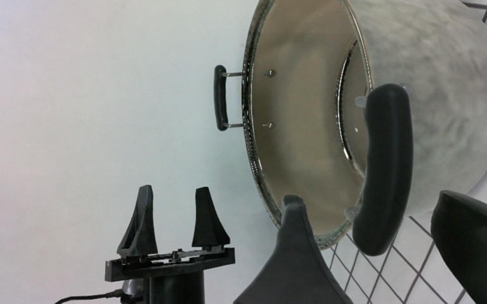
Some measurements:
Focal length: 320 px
Sideways distance, fingertips to the surface at 418,286, in centimeters?
From here, 12.7cm to the right.
distance left right from fingers to the surface at 278,83, in centimeters?
0.5cm to the left to line up with the surface at 278,83.
What is the distance that the fingertips are from the surface at 274,25, in centimeters?
The gap is 24.7cm.
